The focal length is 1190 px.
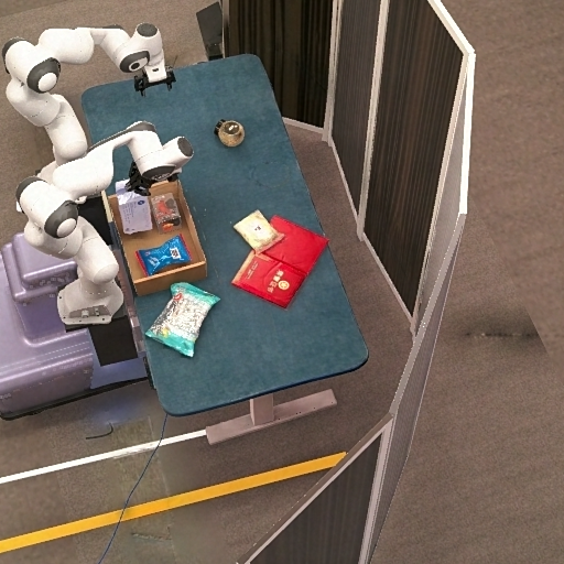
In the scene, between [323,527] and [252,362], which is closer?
[323,527]

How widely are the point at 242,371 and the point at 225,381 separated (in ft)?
0.22

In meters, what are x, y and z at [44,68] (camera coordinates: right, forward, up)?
(-0.731, 3.675, 0.657)

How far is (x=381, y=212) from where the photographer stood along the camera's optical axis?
183.62 inches

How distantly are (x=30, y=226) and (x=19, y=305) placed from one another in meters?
0.74

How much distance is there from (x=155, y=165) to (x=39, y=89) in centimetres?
43.7

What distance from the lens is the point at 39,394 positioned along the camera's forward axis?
4445mm

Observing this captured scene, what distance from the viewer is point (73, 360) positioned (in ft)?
14.36

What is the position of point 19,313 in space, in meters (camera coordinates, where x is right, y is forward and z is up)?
(-0.942, 4.274, -0.113)

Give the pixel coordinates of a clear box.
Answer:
(166, 203)

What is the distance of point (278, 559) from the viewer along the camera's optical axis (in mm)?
2893

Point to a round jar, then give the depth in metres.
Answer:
(231, 137), 4.354 metres

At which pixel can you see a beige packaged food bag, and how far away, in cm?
[260,237], 418.4 cm

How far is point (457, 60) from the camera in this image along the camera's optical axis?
3439 mm

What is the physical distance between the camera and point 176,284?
4.07 m

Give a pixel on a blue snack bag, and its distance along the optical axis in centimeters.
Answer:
[165, 252], 411.9 centimeters

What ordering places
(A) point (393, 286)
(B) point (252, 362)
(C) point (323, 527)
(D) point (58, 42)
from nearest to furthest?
1. (C) point (323, 527)
2. (D) point (58, 42)
3. (B) point (252, 362)
4. (A) point (393, 286)

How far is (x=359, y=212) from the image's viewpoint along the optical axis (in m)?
4.93

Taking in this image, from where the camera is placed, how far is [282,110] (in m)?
5.25

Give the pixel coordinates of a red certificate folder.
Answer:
(280, 280)

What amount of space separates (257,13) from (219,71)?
339 millimetres

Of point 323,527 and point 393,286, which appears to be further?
point 393,286
